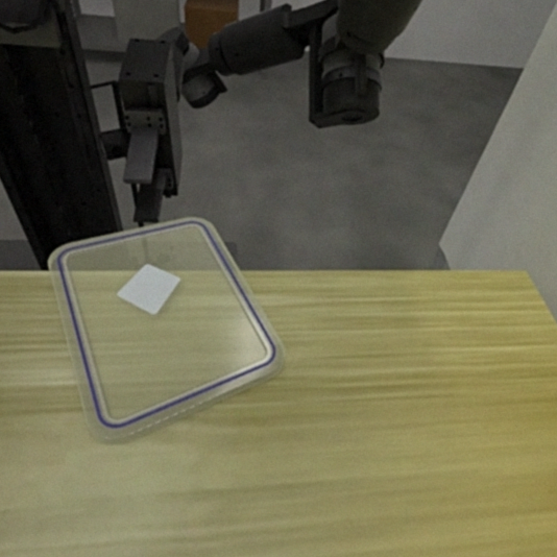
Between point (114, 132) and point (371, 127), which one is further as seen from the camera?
point (371, 127)

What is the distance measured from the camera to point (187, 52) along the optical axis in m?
0.620

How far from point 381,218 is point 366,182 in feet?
0.741

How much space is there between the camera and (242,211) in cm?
158.8

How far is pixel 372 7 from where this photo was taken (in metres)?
0.362

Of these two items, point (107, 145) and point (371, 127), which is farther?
point (371, 127)

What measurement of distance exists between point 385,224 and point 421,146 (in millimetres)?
636

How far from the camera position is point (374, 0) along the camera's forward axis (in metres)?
0.353

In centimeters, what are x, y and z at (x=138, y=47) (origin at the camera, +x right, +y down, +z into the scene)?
(-14.8, -24.7, 46.1)

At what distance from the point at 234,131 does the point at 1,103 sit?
142.6 centimetres

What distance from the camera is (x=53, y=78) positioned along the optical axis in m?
0.562

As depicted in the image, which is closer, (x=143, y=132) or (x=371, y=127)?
(x=143, y=132)

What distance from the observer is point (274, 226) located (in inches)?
60.97

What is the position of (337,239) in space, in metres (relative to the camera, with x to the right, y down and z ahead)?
(0.211, -0.142, 1.534)

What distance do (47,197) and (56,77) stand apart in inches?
8.18

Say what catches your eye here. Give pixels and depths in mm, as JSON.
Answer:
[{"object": "clear lid", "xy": [167, 289], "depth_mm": 382}]

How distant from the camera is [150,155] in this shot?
432mm

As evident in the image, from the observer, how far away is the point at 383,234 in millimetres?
1573
